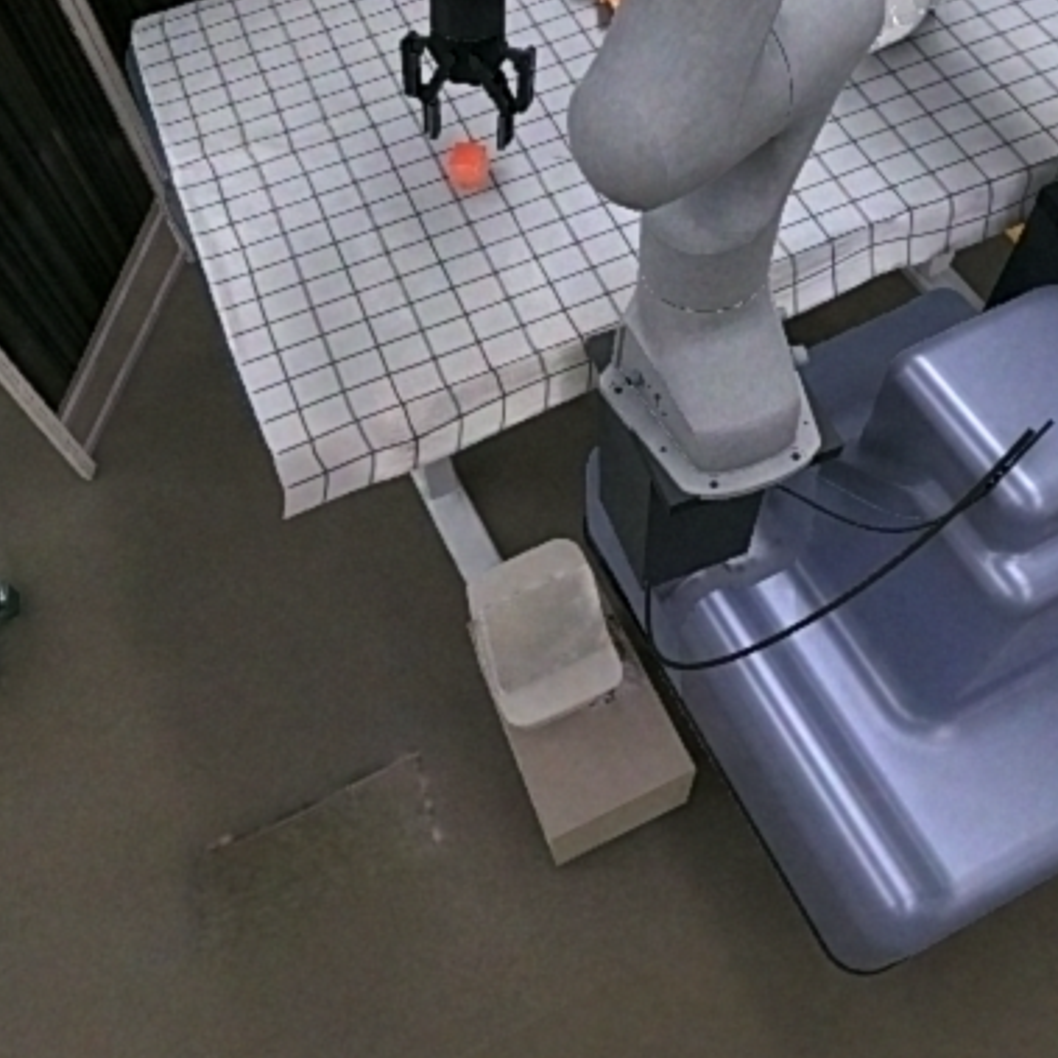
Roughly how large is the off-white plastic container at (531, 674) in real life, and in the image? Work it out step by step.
Actual size ≈ 21.5 cm
Opposite edges: (517, 555), (566, 708)
Size in the image = √((566 - 517)² + (708 - 555)²) = 161 px
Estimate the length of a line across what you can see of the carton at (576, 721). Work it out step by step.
Actual size ≈ 21.0 cm
Opposite edges: (514, 753), (652, 684)
Size in the image = √((652 - 514)² + (753 - 684)²) = 154 px
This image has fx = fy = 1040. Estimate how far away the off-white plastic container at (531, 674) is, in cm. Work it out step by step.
Distance from the camera = focal length × actual size / size in the image = 1040 × 21.5 / 161 = 138.9 cm
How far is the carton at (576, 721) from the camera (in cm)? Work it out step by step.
Distance from the camera = focal length × actual size / size in the image = 1040 × 21.0 / 154 = 141.8 cm
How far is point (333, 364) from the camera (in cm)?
104.6
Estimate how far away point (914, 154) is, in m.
1.13
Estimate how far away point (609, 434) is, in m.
1.14
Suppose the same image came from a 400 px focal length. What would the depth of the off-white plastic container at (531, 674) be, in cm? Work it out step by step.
Distance from the camera = focal length × actual size / size in the image = 400 × 21.5 / 161 = 53.4 cm
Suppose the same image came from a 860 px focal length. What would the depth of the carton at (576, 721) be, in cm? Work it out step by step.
Distance from the camera = focal length × actual size / size in the image = 860 × 21.0 / 154 = 117.3 cm
